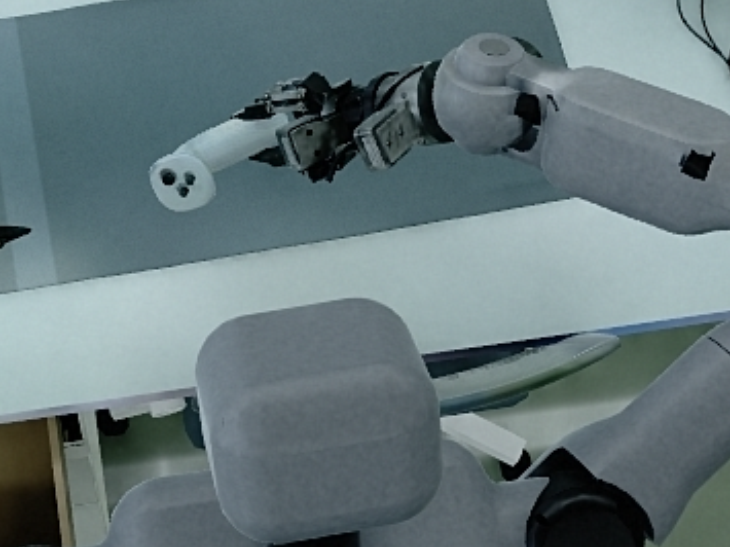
> camera to the white controller at (x=179, y=192) distance pls
Approximately 1.83 m
> camera to the spot at pixel (x=582, y=354) distance pls
Approximately 1.88 m
> camera to the spot at pixel (x=377, y=79) distance pls
Approximately 1.71 m
> camera to the spot at pixel (x=387, y=27) distance pls
Approximately 2.22 m
> camera to the spot at pixel (x=593, y=515) distance pls
Approximately 1.46 m
> camera to the spot at pixel (x=107, y=13) distance pls
Approximately 2.20 m
> distance the white controller at (x=179, y=192) and the spot at pixel (x=114, y=85)
Approximately 0.37 m
> The spot at pixel (x=114, y=85) closer than the spot at pixel (x=706, y=107)?
No
